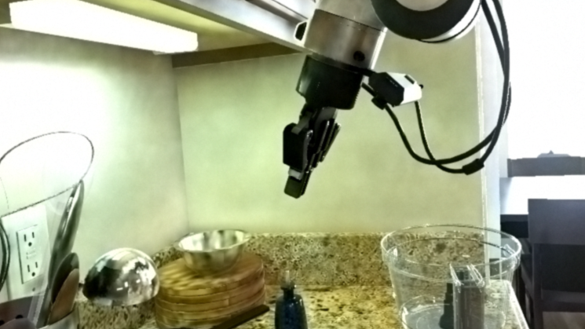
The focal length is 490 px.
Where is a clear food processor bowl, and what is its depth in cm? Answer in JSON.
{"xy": [453, 266], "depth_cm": 65.5}
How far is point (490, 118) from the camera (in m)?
1.039
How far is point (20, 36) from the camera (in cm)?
64.1
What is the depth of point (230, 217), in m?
1.028
